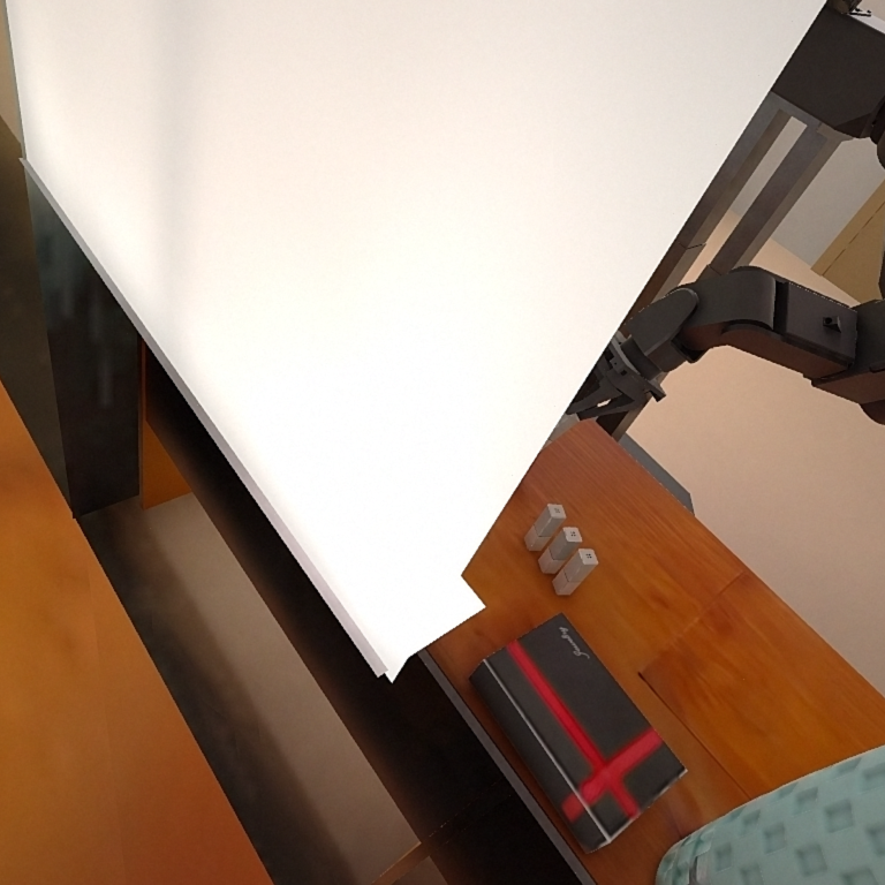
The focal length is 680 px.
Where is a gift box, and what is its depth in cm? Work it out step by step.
Position in the image: (564, 747)
Opposite edges: (526, 765), (627, 695)
Apparent size = sqrt((627 - 526)^2 + (765 - 695)^2) = 123 px
Actual size: about 13.8 cm
Distance from the camera = focal length * actual size / apparent size = 680 * 13.8 / 123 = 76.3 cm
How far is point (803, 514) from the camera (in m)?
2.321
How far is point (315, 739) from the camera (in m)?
1.408
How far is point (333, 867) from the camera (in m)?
1.267
